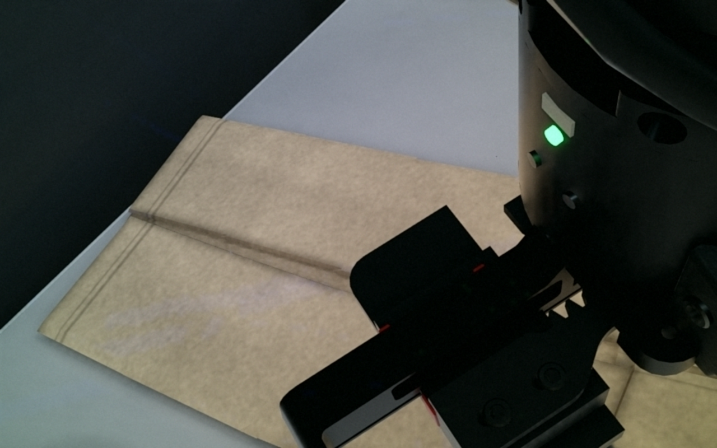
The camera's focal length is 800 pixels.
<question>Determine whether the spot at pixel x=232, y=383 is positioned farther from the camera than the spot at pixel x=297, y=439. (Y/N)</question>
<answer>Y.</answer>
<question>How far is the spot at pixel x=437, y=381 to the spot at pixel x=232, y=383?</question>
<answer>23.2 centimeters.</answer>
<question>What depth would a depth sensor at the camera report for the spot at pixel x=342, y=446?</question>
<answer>15.6 centimeters.</answer>
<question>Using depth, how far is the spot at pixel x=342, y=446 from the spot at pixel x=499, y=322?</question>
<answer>3.9 centimeters.</answer>
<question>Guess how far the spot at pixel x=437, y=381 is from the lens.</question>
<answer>15.5 centimeters.</answer>
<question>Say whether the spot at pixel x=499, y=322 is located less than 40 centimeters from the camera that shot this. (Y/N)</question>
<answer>Y.</answer>
